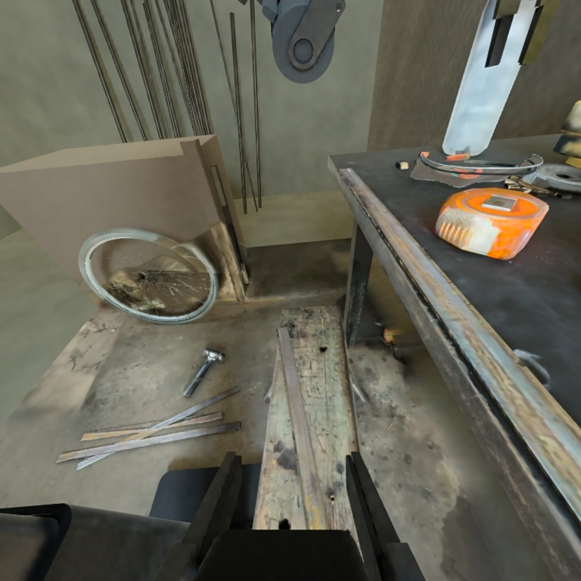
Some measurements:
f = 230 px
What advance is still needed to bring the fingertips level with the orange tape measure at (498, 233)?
10.7 cm

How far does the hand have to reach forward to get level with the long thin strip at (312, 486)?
23.7 cm

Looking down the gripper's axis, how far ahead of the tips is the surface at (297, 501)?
22.8 cm

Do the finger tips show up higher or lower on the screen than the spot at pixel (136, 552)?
higher

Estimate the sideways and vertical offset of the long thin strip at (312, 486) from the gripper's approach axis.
2.4 cm to the right / 21.9 cm down

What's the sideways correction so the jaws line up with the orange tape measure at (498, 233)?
19.1 cm to the right

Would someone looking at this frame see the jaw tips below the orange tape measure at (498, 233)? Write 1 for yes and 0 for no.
1

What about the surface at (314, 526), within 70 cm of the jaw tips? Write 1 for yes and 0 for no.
1

